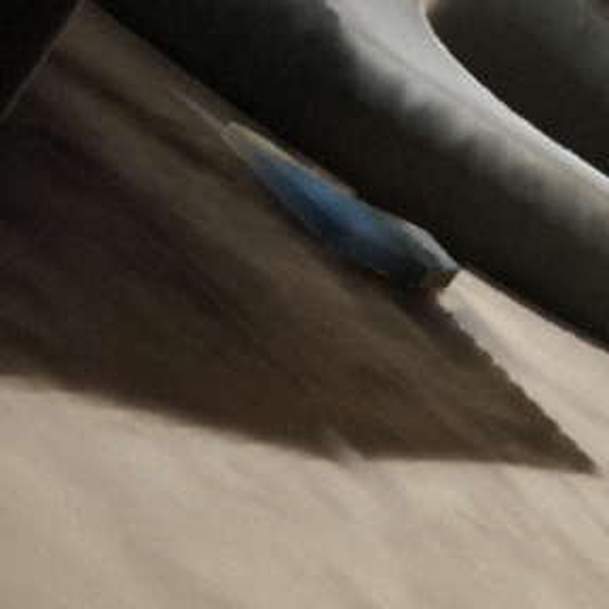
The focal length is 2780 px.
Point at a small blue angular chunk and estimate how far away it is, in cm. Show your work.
Pixel: (381, 235)
Endpoints: (245, 162), (452, 282)
Size in the image = √((452 - 245)² + (282 - 162)²) = 239 px
Physical size ≈ 5.3 cm
Depth = focal length × physical size / size in the image = 2780 × 5.3 / 239 = 61.6 cm
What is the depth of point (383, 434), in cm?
48.9
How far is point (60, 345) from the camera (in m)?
0.420
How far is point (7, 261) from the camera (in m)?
0.439
